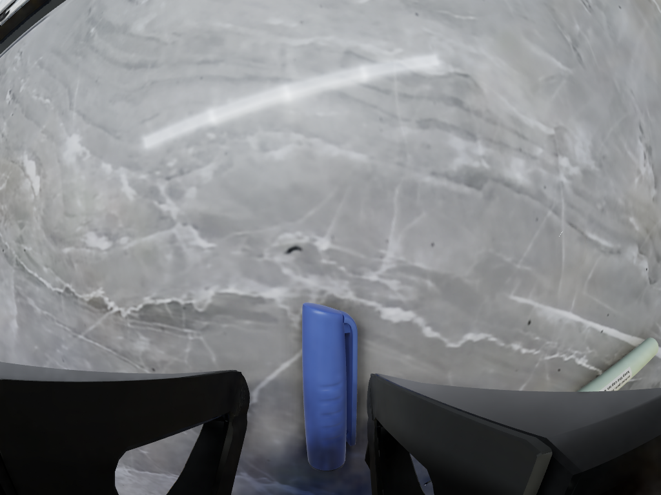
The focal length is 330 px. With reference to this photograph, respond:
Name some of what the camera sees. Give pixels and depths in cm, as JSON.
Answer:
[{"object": "blue pen cap", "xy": [340, 405], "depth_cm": 9.3}, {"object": "pale green pen", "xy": [616, 378], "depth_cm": 9.4}]

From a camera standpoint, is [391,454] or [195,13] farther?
[195,13]

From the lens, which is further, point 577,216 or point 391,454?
point 577,216

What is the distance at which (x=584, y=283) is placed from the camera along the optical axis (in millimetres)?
103

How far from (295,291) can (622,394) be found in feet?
0.30

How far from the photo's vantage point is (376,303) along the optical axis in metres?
0.10

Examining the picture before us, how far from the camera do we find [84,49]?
10.1 cm

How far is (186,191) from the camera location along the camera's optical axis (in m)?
0.10

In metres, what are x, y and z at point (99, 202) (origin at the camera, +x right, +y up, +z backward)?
(-0.089, 0.018, -0.104)

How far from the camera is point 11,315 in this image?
0.11 m

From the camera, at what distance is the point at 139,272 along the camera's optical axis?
4.11 inches

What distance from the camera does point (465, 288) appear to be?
103 mm

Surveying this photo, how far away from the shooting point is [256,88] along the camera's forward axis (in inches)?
3.98

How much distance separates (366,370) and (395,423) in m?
0.06

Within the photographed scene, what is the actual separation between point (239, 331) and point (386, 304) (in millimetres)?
50

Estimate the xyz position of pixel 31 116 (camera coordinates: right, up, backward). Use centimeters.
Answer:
(-14.5, 6.4, -10.2)

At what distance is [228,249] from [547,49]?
0.15m
